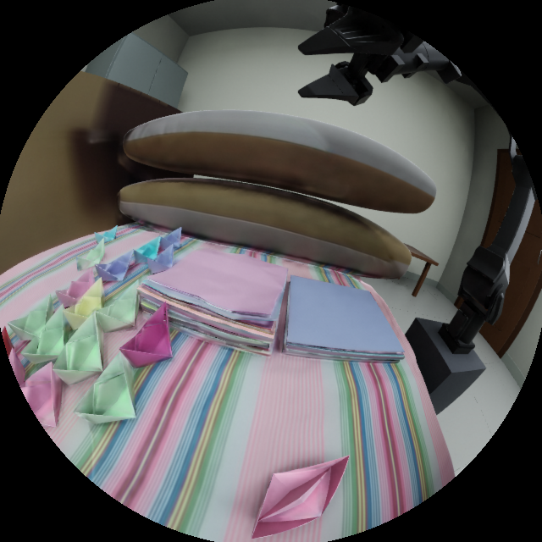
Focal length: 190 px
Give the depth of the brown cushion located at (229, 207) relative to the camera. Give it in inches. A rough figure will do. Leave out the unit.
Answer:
14
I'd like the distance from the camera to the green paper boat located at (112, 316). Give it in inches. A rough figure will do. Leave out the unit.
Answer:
5
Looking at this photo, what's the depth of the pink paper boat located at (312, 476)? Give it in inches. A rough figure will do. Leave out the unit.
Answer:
3
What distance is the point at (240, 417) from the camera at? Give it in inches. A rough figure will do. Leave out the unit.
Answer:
4
